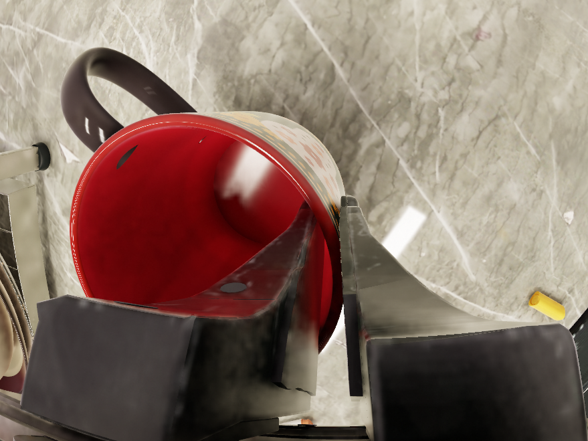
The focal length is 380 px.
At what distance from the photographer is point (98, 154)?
0.386 ft

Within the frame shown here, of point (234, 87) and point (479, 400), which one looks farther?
point (234, 87)

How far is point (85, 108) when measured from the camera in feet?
0.398

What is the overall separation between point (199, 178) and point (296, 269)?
0.164 metres

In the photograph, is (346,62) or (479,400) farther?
(346,62)

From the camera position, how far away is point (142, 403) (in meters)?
0.030

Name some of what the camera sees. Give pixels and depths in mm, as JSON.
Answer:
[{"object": "yellow pen cap", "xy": [538, 304], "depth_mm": 226}, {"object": "metal dish rack", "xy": [17, 162], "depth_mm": 251}]

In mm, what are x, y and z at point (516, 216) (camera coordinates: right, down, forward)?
(147, 0, 223)

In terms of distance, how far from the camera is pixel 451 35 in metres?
0.197

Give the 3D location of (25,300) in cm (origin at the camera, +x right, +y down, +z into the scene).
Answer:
(-24.0, 7.6, 27.8)

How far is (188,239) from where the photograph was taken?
219 mm

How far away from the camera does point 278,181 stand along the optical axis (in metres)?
0.237

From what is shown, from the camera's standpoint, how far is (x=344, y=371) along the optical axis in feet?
0.936

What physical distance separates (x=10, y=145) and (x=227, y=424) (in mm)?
374

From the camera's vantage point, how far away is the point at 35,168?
273 mm

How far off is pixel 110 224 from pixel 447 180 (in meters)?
0.193

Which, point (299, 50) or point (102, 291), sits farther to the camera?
point (299, 50)

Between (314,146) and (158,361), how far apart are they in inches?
5.54
